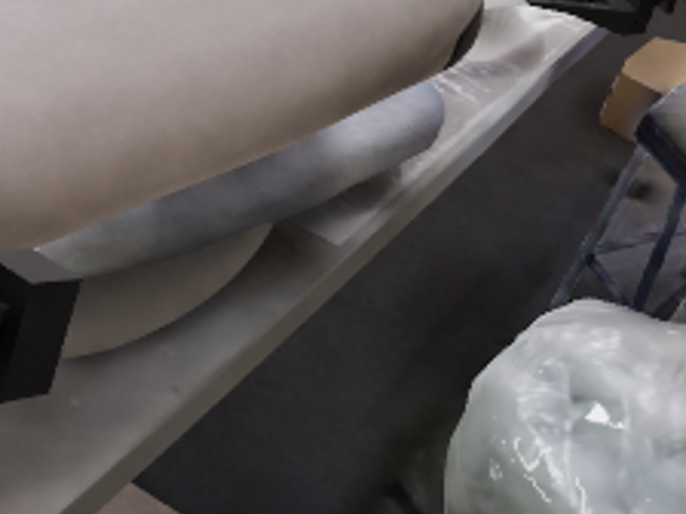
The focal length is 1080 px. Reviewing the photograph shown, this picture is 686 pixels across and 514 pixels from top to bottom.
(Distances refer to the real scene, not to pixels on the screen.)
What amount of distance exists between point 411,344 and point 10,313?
1622 mm

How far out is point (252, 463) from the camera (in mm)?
1586

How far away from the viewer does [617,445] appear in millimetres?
1406

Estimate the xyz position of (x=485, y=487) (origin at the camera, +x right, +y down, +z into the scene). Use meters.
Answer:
(0.180, 0.300, 1.420)

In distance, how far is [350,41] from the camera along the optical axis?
578mm

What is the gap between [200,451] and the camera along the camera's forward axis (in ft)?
5.166

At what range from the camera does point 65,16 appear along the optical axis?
0.502 metres

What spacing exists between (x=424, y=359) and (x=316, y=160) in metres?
1.196

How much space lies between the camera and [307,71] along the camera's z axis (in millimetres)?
552

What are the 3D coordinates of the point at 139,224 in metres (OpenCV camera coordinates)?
(-0.121, -0.019, 0.631)

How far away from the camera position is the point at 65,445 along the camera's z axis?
0.533 m

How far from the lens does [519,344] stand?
1.620 metres

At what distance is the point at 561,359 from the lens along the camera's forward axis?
5.044 ft

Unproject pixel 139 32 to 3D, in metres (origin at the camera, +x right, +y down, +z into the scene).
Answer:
(-0.097, -0.106, 0.509)
